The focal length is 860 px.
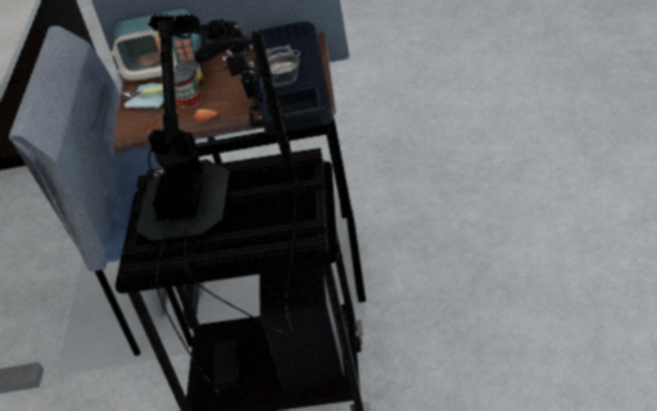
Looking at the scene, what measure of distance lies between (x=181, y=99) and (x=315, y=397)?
0.844 m

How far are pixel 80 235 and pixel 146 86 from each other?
45.1 cm

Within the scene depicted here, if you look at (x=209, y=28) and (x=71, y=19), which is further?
(x=71, y=19)

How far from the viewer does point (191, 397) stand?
226.7 centimetres

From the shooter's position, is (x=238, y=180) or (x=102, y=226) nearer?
(x=238, y=180)

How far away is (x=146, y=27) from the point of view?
91.77 inches

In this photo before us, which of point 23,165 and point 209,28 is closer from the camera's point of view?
point 209,28

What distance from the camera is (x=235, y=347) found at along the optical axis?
7.586ft

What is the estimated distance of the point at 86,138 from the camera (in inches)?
90.55

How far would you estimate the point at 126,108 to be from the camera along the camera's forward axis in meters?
2.313

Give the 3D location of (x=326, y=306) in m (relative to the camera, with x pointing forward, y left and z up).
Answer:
(2.020, 0.005, -0.237)

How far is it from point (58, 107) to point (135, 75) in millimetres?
256

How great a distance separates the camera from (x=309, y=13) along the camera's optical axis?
244.7 cm

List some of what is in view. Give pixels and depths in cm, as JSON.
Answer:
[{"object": "light blue towel", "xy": [150, 100], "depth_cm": 230.1}]

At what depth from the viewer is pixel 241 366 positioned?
230.4cm

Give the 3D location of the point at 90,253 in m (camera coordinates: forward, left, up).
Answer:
(2.274, 0.630, -0.127)

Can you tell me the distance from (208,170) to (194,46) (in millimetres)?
446

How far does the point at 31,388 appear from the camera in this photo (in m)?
2.596
